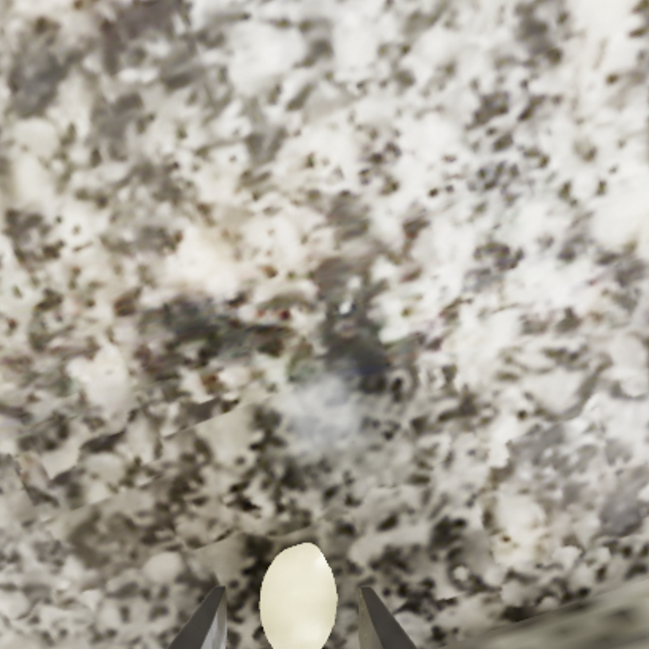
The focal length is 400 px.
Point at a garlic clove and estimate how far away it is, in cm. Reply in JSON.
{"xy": [307, 608], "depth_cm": 9.1}
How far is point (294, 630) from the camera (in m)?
0.090
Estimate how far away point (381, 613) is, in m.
0.088
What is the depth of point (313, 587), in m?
0.092
